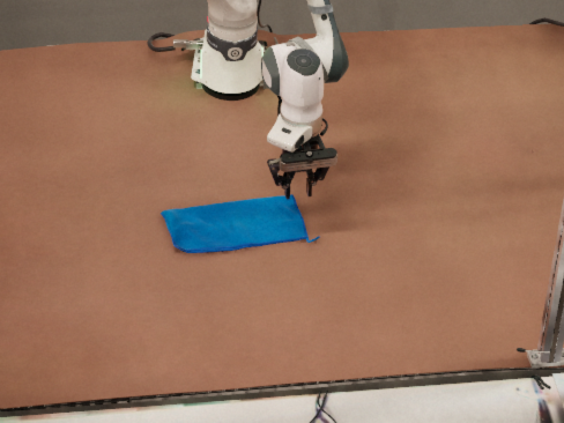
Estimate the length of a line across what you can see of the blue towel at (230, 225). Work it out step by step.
Actual size ≈ 29.0 cm
Opposite edges: (169, 232), (302, 218)
Apparent size = √((302 - 169)² + (232 - 218)²) = 134 px
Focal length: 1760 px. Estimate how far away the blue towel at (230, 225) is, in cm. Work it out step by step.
Depth = focal length × actual size / apparent size = 1760 × 29.0 / 134 = 380.9 cm
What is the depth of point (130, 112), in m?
4.089
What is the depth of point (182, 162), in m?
3.962
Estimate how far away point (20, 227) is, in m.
3.758
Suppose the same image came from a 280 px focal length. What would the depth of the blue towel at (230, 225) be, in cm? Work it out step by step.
Depth = focal length × actual size / apparent size = 280 × 29.0 / 134 = 60.6 cm
